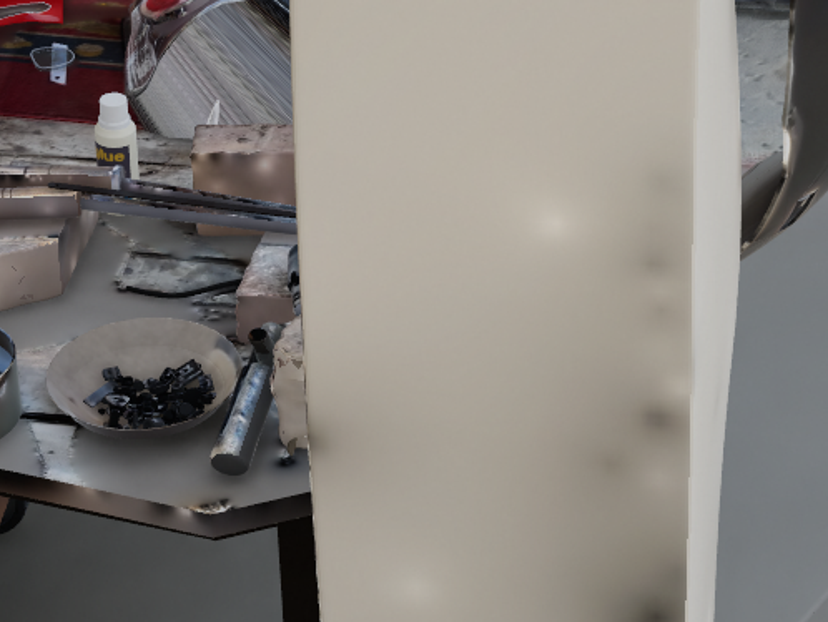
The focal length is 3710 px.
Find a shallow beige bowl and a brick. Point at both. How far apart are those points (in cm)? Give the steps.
Shallow beige bowl: pixel (140, 336), depth: about 395.3 cm
Brick: pixel (22, 268), depth: about 403.8 cm
Gap in the image plane: about 15.5 cm
Depth gap = 403.8 - 395.3 = 8.5 cm
Total distance = sqrt(gap in the image plane^2 + depth gap^2) = sqrt(15.5^2 + 8.5^2) = 17.7 cm
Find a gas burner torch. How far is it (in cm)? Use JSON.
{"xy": [248, 399], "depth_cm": 379.4}
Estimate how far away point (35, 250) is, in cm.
403.4
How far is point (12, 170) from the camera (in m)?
4.098
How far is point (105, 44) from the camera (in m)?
4.559
